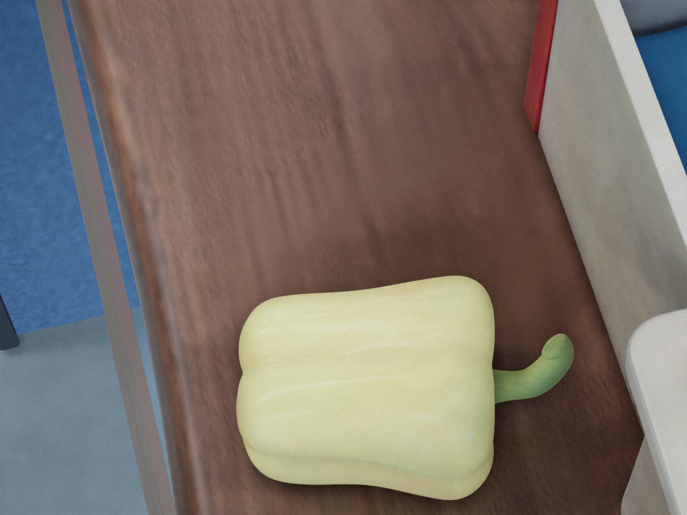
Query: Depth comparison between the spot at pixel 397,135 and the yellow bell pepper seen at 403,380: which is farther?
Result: spot at pixel 397,135
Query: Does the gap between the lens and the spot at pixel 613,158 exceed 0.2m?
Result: yep
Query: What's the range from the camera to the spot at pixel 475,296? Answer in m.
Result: 0.403
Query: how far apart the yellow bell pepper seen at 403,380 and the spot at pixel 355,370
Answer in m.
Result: 0.011
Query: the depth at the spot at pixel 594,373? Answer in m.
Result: 0.436
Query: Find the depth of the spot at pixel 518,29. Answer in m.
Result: 0.477
